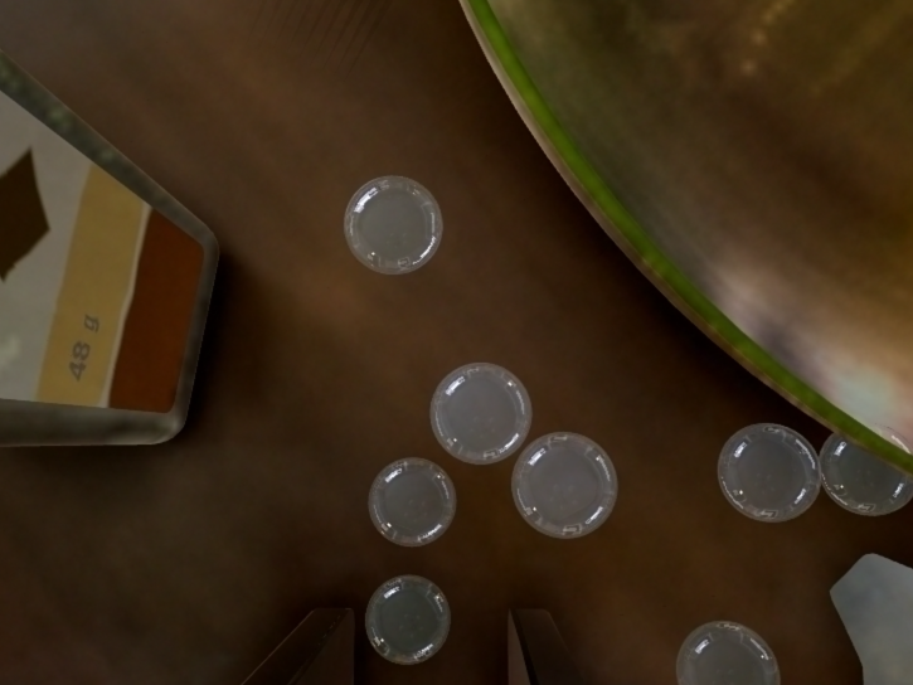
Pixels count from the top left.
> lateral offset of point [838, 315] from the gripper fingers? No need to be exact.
Right 8 cm.
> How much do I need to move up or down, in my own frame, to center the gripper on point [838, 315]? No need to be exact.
Up 6 cm.
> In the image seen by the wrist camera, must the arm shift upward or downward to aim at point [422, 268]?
Up.
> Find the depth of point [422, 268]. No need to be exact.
10 cm.
